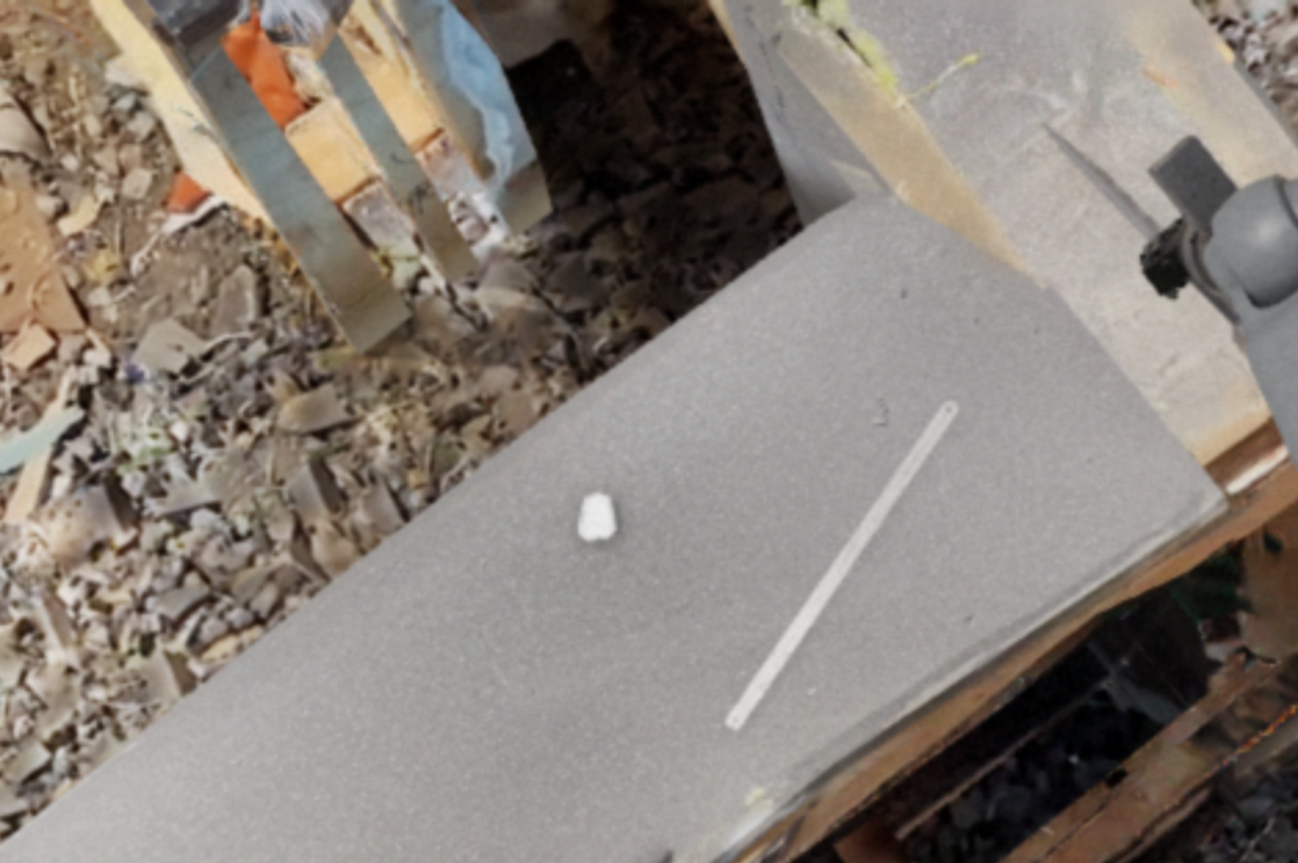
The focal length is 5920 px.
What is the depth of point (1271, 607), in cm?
484.2
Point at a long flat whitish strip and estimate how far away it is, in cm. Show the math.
Location: (823, 593)
Endpoints: (730, 727), (954, 401)
Span in pixels = sqrt((954 - 730)^2 + (727 - 401)^2) = 396 px
Actual span: about 30.6 cm
Distance from the camera = focal length * actual span / span in pixels = 5920 * 30.6 / 396 = 457.5 cm
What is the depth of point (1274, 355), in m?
4.105
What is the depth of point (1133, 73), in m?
4.578
